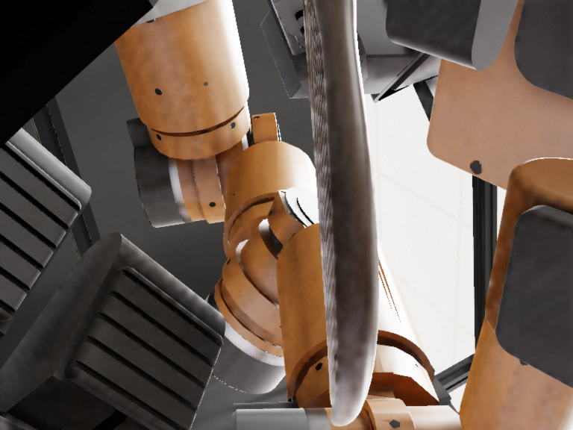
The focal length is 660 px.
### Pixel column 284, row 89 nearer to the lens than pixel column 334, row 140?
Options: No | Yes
No

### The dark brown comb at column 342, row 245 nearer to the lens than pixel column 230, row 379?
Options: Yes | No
Yes

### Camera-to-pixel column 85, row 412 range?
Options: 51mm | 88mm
88mm

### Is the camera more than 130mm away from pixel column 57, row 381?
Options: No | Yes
No

